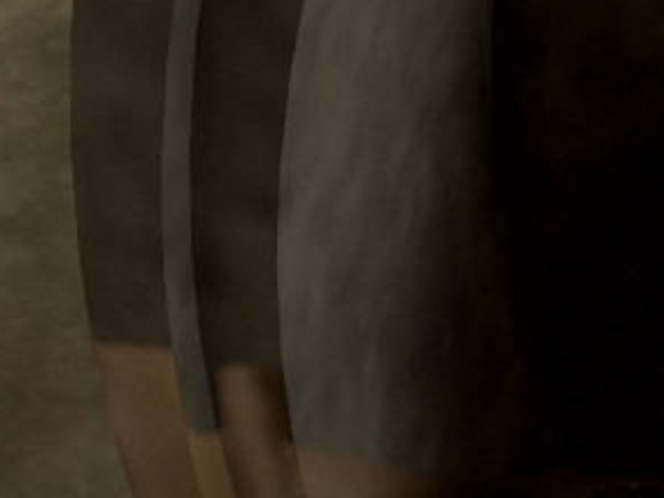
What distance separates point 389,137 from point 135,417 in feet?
0.077

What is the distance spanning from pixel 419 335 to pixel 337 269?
17mm

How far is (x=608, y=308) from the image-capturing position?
4.68 inches

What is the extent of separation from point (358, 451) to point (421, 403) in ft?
0.035

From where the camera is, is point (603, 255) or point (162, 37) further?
point (603, 255)

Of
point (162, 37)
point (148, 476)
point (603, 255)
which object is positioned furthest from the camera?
point (603, 255)

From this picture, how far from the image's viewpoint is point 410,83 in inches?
3.63

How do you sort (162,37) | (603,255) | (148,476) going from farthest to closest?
(603,255) → (148,476) → (162,37)

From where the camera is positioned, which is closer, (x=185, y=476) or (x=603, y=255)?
(x=185, y=476)

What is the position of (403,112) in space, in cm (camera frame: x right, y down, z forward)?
(0.5, -0.9, 9.2)

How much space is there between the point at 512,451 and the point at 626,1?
39 millimetres

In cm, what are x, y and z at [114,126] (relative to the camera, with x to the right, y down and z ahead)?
(-1.1, -0.6, 7.2)

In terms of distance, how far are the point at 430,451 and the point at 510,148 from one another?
0.083 feet

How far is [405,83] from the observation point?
9.1cm

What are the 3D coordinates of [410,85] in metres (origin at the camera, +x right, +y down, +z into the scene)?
(0.005, -0.011, 0.092)

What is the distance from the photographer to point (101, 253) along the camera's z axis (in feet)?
0.256

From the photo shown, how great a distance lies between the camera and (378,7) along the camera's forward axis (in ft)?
0.265

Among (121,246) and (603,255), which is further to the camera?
(603,255)

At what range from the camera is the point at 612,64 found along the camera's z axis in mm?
105

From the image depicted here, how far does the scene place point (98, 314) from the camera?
8.1cm

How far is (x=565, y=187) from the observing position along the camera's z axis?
0.113 m

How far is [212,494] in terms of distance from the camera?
0.088 meters
